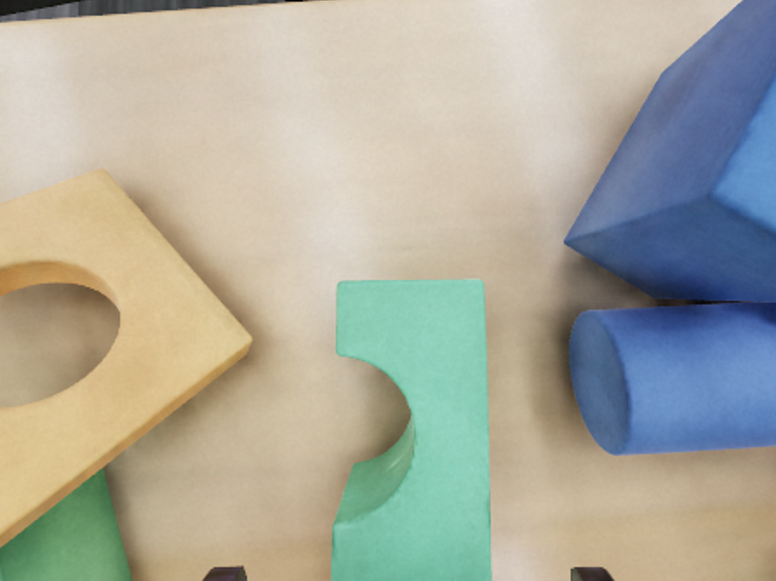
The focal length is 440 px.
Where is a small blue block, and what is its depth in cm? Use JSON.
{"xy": [702, 381], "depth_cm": 10.6}
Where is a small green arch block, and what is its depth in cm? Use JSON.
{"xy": [392, 560], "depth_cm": 10.1}
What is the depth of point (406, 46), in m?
0.16
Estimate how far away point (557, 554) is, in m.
0.14
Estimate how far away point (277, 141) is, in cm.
15.5
